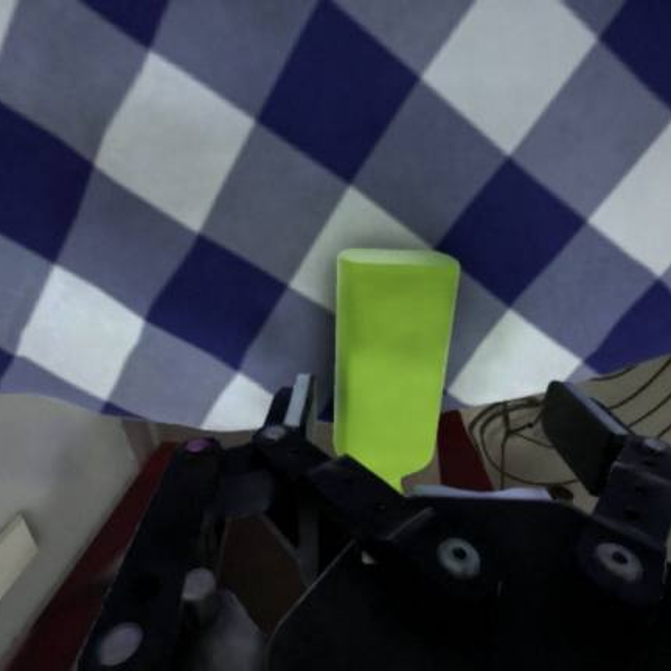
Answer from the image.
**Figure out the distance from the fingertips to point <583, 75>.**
Approximately 12.1 cm.

